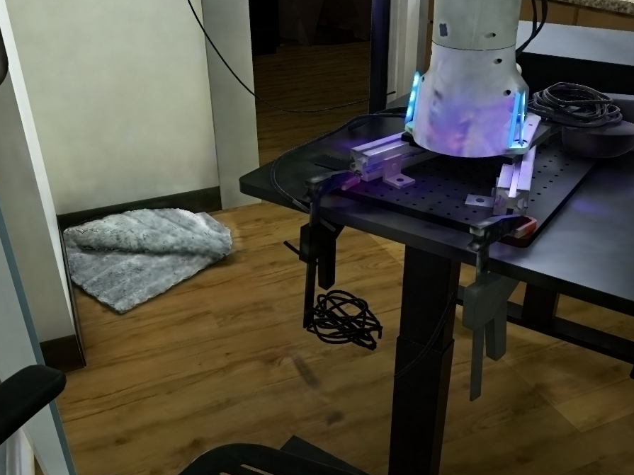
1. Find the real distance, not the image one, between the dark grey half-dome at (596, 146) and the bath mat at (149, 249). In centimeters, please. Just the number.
165.8
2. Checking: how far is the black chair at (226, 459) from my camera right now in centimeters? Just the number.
82.8
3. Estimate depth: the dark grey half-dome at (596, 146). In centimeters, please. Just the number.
98.3
